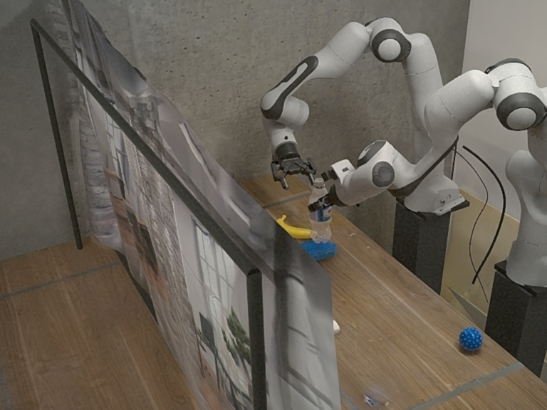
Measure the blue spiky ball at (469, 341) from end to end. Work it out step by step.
Real span ≈ 6.0 cm
Edge pixels: (465, 349), (476, 328)
Apparent span = √((476 − 465)² + (349 − 328)²) = 24 px
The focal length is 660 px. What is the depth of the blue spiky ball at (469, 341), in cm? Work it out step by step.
Depth = focal length × real span / apparent span = 660 × 6.0 / 24 = 165.0 cm
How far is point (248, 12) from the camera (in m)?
2.30
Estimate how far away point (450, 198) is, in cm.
236.3
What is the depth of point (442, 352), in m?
1.73
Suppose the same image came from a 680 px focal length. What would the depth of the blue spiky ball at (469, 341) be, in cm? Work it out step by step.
Depth = focal length × real span / apparent span = 680 × 6.0 / 24 = 170.0 cm
